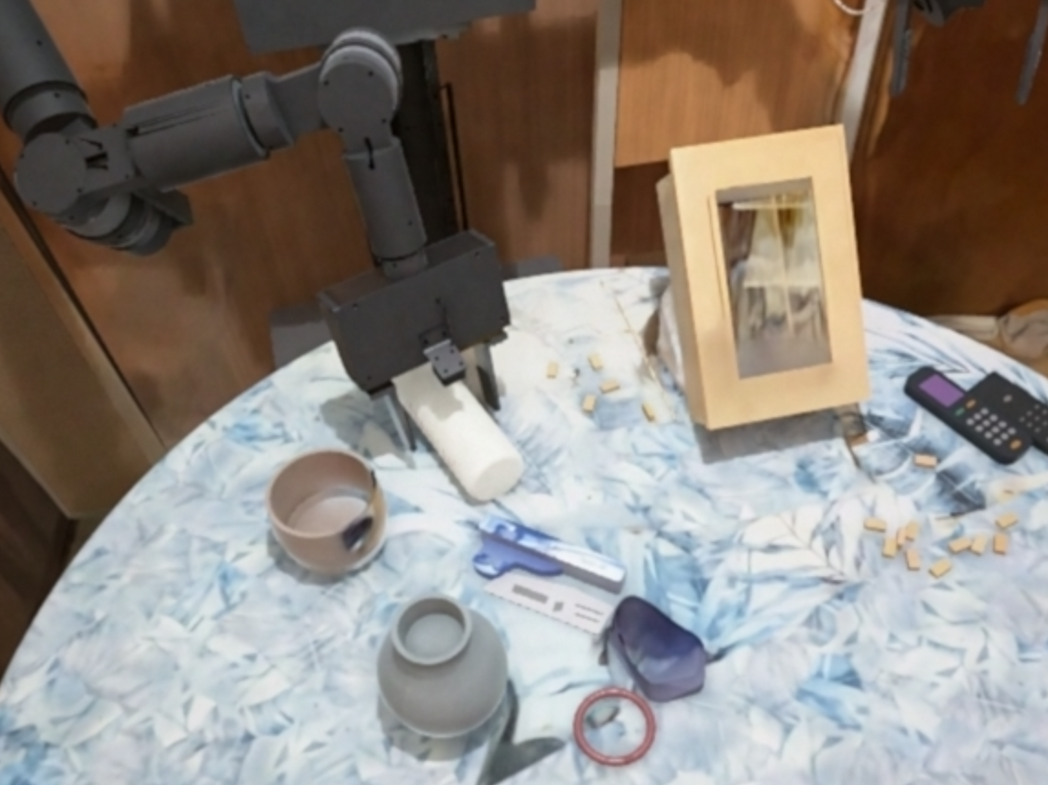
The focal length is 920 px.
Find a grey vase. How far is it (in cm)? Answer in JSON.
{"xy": [436, 657], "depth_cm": 66.3}
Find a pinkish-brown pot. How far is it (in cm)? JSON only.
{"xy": [331, 507], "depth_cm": 87.9}
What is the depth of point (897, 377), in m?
0.974
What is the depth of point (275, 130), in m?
0.723
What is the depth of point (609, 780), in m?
0.732
